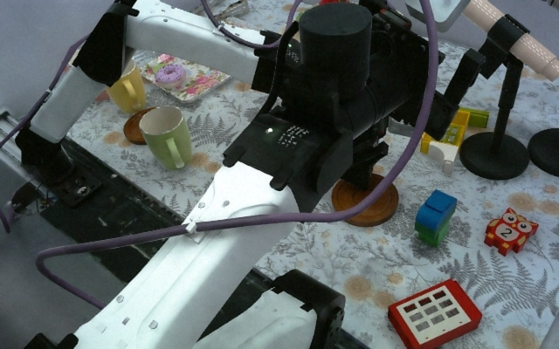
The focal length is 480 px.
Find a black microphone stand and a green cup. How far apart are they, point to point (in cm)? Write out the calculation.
Black microphone stand: at (494, 147), depth ≈ 81.5 cm
Green cup: at (162, 138), depth ≈ 84.6 cm
Difference across the image ≈ 56.7 cm
Depth difference = 84.6 - 81.5 = 3.1 cm
Total distance = √(difference across the image² + depth difference²) = √(56.7² + 3.1²) = 56.8 cm
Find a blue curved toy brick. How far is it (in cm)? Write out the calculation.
Position in the image: (435, 210)
Edges: (423, 225), (447, 194)
Apparent size = √((447 - 423)² + (225 - 194)²) = 39 px
Physical size ≈ 5.9 cm
Distance = focal length · physical size / apparent size = 480 · 5.9 / 39 = 72.6 cm
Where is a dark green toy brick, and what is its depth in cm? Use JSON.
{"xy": [428, 230], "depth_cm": 68.9}
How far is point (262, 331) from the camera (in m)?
0.460
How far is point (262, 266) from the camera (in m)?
0.746
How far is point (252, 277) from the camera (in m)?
0.747
